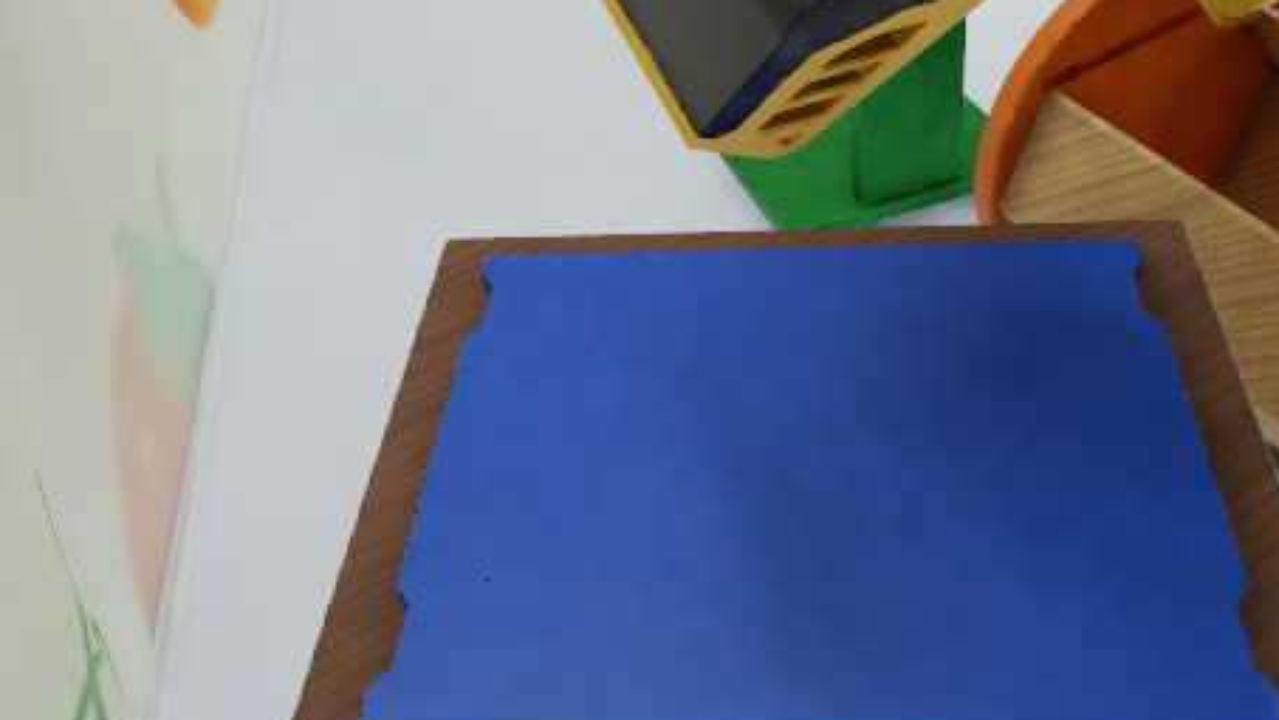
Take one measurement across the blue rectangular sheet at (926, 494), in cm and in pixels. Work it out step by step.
Physical size ~ 13.0 cm
Edge pixels: (420, 494), (1219, 494)
Apparent size = 1219 - 420 = 799 px
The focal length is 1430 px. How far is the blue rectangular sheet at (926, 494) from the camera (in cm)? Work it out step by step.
Depth = focal length * physical size / apparent size = 1430 * 13.0 / 799 = 23.3 cm
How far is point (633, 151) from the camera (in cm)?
62.0
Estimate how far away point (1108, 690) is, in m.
0.20
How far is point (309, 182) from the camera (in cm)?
62.1
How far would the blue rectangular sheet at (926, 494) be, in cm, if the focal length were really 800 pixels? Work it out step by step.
Depth = focal length * physical size / apparent size = 800 * 13.0 / 799 = 13.0 cm
